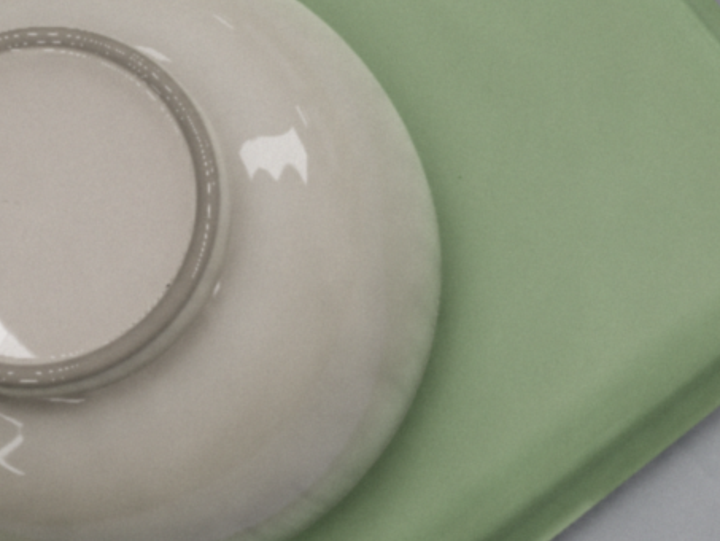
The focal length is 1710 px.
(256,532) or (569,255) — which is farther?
(569,255)

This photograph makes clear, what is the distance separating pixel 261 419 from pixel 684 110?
0.340 ft

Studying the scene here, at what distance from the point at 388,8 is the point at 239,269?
0.083 m

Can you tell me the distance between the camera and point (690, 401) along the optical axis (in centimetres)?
31.2

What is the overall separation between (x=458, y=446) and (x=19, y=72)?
4.07 inches

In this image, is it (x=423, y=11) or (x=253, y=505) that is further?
(x=423, y=11)

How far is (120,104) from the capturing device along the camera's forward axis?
0.257m

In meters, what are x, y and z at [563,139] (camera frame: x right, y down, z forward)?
(0.038, -0.024, 0.313)

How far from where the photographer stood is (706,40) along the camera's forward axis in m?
0.316

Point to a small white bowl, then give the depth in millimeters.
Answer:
(191, 274), 249 millimeters

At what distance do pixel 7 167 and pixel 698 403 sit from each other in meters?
0.134

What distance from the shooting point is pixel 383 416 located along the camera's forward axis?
0.287 meters

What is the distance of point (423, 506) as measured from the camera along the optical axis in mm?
305

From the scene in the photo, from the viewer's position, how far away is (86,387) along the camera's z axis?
0.829 feet

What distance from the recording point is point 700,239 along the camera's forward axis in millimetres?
308

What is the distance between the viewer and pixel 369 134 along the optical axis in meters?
0.277

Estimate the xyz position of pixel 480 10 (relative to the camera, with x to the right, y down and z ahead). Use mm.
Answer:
(23, -49, 319)
